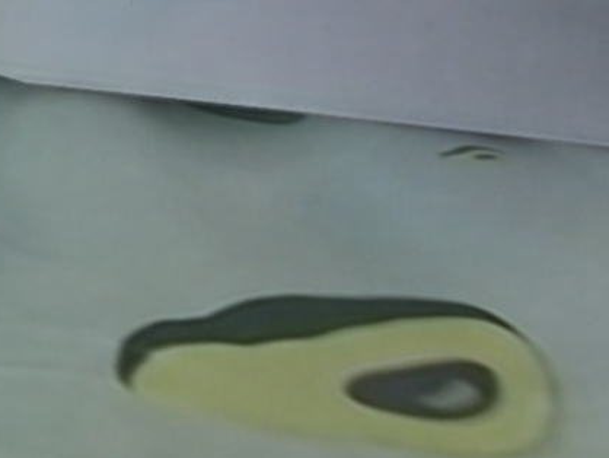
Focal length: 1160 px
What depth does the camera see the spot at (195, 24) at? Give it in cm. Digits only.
42.9
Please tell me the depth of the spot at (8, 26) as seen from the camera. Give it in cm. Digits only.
45.1
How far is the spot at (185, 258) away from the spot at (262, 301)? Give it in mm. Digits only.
33
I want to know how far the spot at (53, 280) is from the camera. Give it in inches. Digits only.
11.8
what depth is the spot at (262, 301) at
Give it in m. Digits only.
0.290
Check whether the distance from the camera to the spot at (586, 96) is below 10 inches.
no
